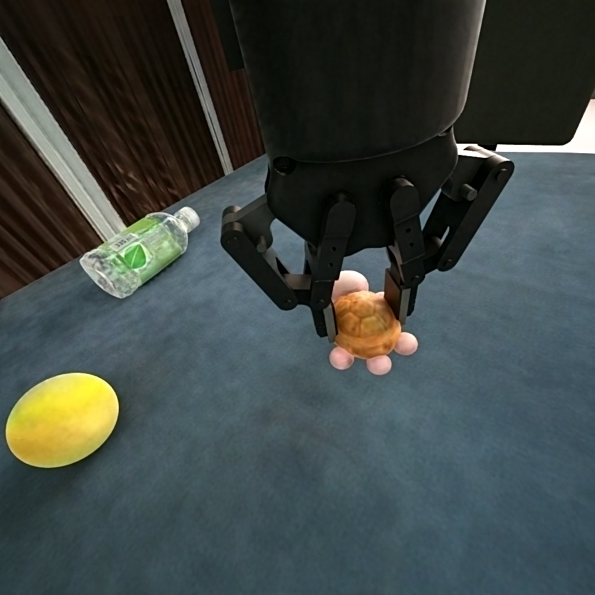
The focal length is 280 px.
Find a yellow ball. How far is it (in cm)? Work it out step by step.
Location: (47, 435)
Edges: (42, 381), (81, 459)
Size in the image = √((81 − 42)² + (459 − 381)²) = 87 px
True size ≈ 6.0 cm
Depth = focal length × true size / size in the image = 280 × 6.0 / 87 = 19.3 cm
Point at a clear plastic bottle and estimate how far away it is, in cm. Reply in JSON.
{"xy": [114, 271], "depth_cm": 32.6}
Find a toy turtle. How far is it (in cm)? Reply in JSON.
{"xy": [368, 327], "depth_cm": 17.5}
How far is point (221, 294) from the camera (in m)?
0.332
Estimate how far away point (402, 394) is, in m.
0.207
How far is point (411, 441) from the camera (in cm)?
18.4
